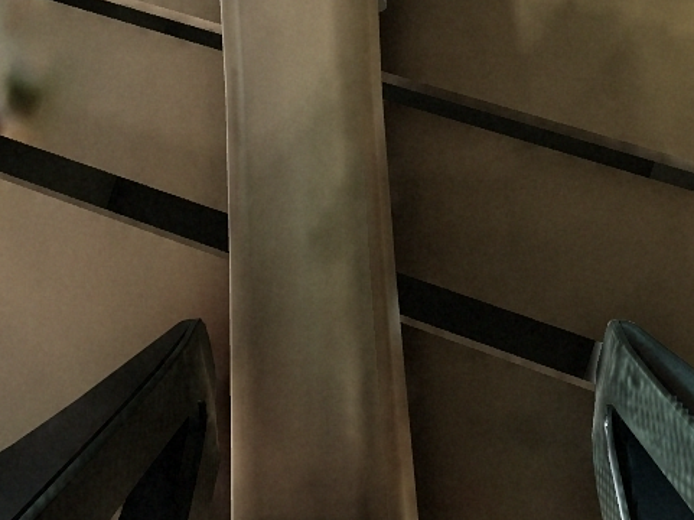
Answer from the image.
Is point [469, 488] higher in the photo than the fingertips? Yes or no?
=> No.
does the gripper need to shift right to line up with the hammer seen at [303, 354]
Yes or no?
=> No.
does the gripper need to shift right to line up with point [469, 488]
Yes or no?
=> Yes.
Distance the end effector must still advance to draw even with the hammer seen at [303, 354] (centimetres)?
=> 0.9 centimetres.
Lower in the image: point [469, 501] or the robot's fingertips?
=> Point [469, 501].
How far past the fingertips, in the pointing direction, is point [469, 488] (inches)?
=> 0.4 inches.
